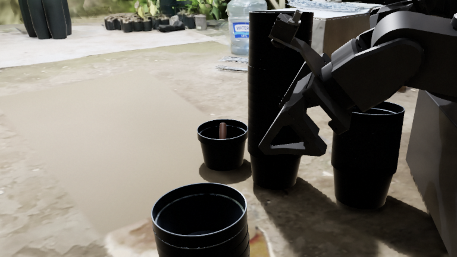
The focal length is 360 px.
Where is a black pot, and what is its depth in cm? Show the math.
Location: (231, 149)
Edges: (200, 145), (245, 145)
Size in pixels = 245 - 200 = 45 px
True size ≈ 12.2 cm
Distance from the camera = focal length · true size / size in pixels = 360 · 12.2 / 45 = 97.6 cm
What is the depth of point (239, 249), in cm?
51.1
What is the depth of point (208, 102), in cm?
150.9
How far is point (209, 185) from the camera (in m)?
0.602
